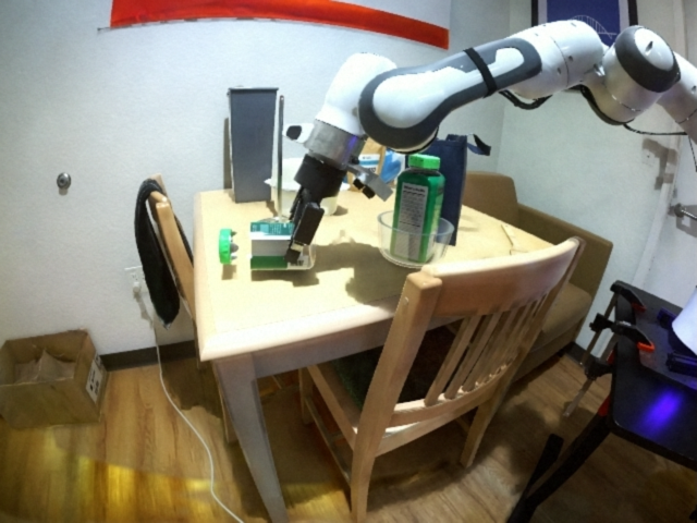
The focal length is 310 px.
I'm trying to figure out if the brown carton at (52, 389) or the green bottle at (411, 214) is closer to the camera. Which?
The green bottle.
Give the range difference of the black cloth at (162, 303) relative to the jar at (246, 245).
243 mm.
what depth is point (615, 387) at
327 mm.
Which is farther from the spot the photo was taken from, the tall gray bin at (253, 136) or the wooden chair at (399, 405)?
The tall gray bin.
